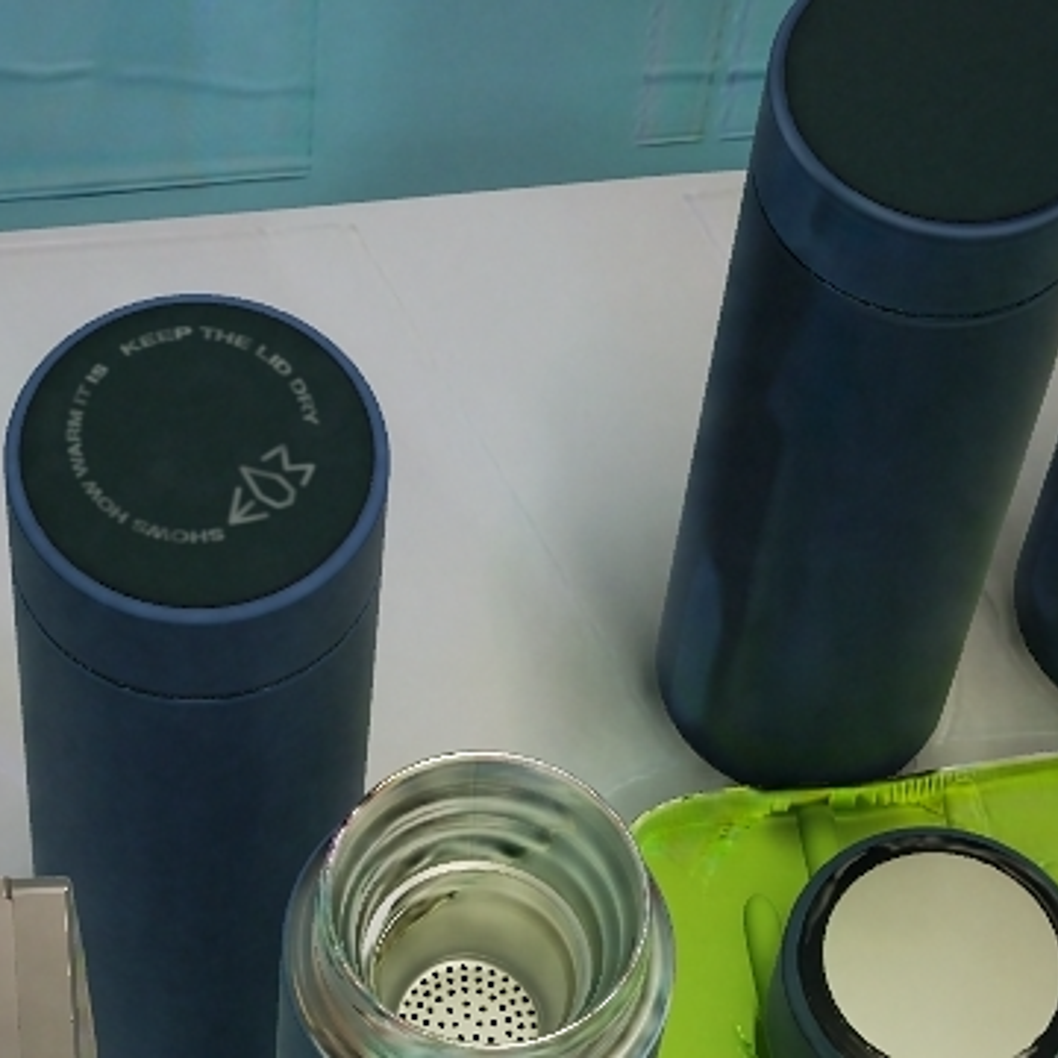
### Give your best guess for how wide the dark blue cylinder at pixel (x=136, y=562) is.
about 2.4 inches

### Could you estimate how far the dark blue cylinder at pixel (x=136, y=562) is from the camera?
about 27.1 inches

